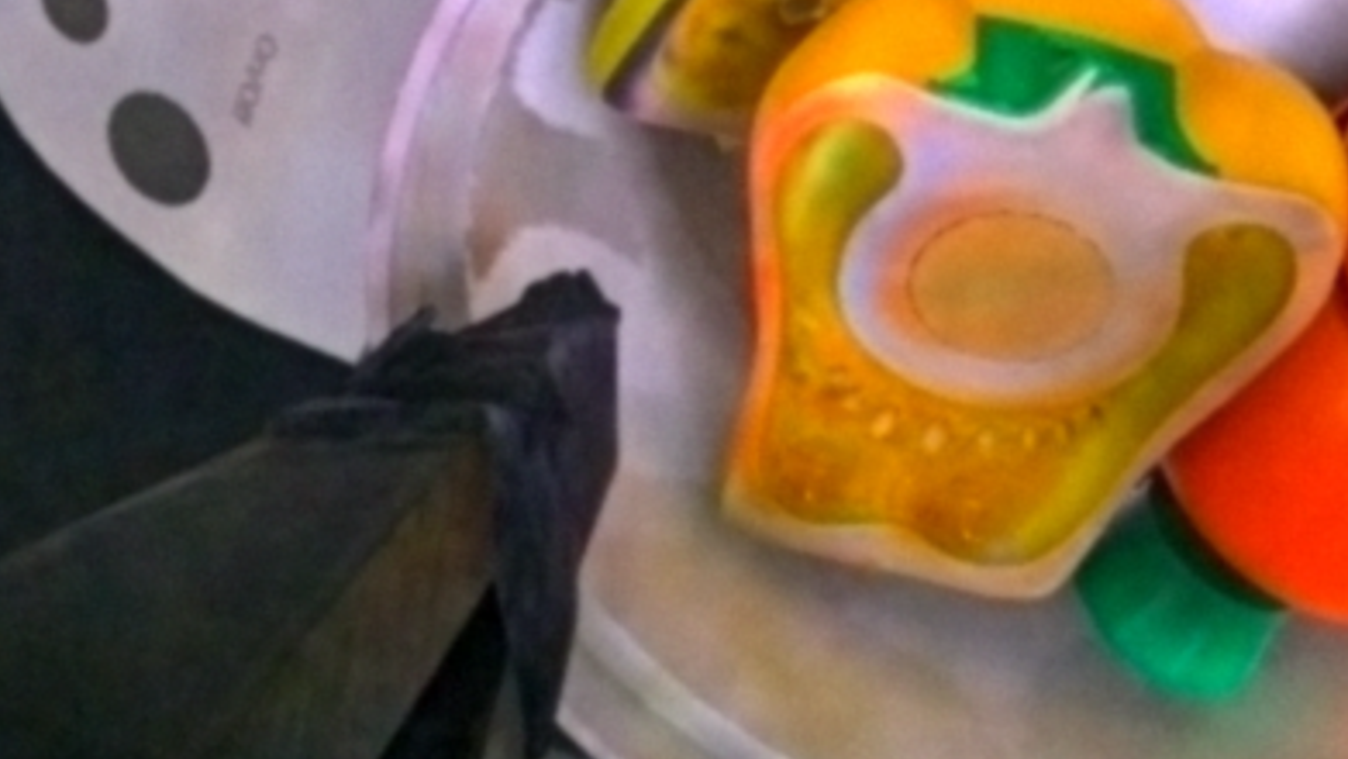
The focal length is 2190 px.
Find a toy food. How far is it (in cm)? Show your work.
Location: (1098, 281)
Opposite edges: (751, 242), (1326, 298)
Span in pixels = √((1326 − 751)² + (298 − 242)²) = 578 px
Real span ≈ 4.4 cm
Distance = focal length × real span ÷ span in pixels = 2190 × 4.4 ÷ 578 = 16.7 cm
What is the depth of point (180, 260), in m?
0.228
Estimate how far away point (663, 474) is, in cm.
18.8
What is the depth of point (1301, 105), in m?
0.165
